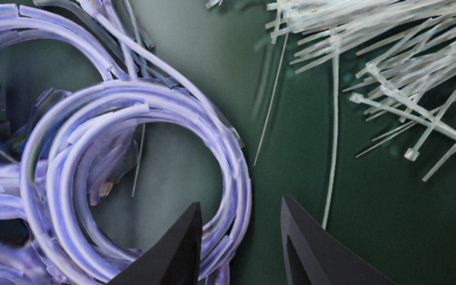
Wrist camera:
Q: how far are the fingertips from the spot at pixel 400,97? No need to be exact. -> Around 0.08 m, I'd say.
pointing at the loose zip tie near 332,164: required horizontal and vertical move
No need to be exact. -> You'd go 0.04 m to the right and 0.01 m up.
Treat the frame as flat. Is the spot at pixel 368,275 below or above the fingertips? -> In the frame, the spot at pixel 368,275 is below the fingertips.
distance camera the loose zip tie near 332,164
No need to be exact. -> 0.12 m from the camera.
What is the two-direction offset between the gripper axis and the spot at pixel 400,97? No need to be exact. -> Aligning the claw with the spot at pixel 400,97 in the gripper's frame takes 0.07 m to the right and 0.04 m up.
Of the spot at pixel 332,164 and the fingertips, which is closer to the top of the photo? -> The spot at pixel 332,164 is nearer the top of the photo than the fingertips.
